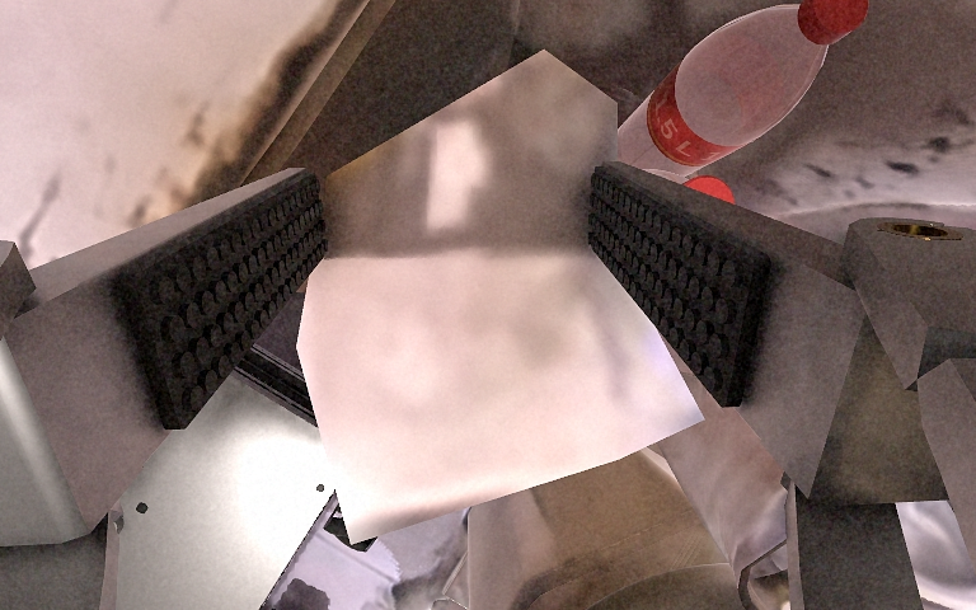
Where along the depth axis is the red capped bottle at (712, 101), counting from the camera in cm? 36.4
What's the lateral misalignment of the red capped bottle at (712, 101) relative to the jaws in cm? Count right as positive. 18.2
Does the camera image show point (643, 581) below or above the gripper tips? below
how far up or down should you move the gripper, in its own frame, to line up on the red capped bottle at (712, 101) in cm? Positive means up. 1.9
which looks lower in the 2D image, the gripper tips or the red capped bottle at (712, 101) the gripper tips
